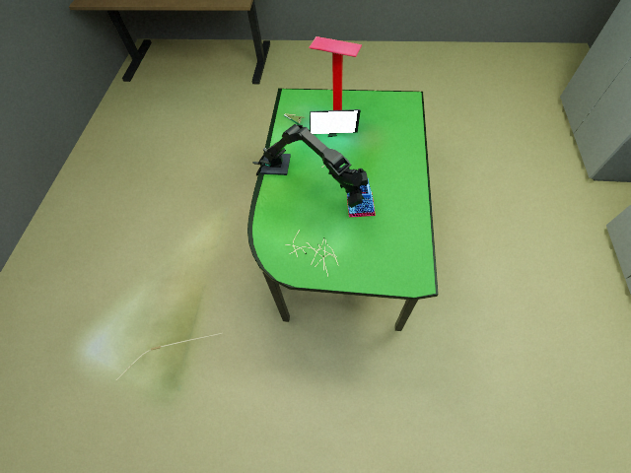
1. Say the depth of the flat rectangular panel at (x=339, y=121). (Unit: m)
1.96 m
2. Length of the flat rectangular panel at (x=339, y=121), in m?
0.27 m
